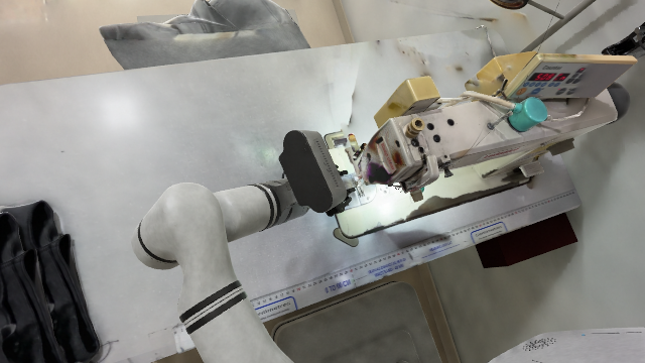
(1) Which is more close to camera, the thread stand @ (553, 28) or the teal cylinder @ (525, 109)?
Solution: teal cylinder
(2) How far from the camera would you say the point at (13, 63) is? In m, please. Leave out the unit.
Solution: 1.350
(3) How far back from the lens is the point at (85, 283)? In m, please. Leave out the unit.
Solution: 0.514
